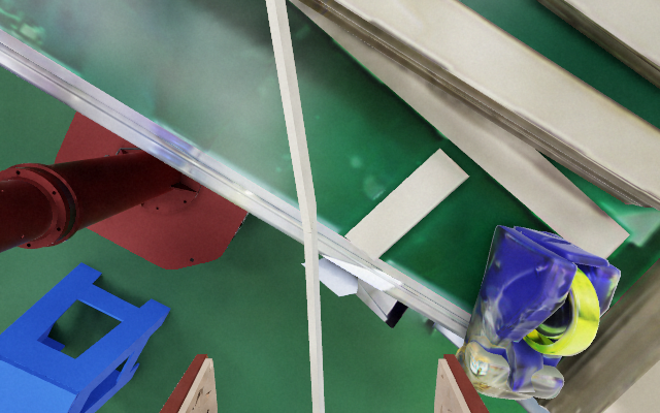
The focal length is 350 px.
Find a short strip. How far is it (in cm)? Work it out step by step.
Location: (425, 195)
Opposite edges: (359, 248), (454, 162)
Size in pixels = √((454 - 359)² + (248 - 162)²) = 128 px
True size ≈ 14.5 cm
Depth = focal length · true size / size in pixels = 350 · 14.5 / 128 = 39.6 cm
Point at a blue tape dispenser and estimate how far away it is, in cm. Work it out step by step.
Location: (507, 345)
Opposite edges: (511, 399), (562, 238)
Size in pixels = √((562 - 511)² + (399 - 238)²) = 169 px
True size ≈ 18.9 cm
Depth = focal length · true size / size in pixels = 350 · 18.9 / 169 = 39.1 cm
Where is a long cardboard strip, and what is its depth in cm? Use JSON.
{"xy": [296, 150], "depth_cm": 13.4}
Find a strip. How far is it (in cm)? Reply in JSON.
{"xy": [527, 164], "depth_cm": 39.1}
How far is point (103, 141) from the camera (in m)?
1.03
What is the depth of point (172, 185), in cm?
99.4
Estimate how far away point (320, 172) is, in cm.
39.4
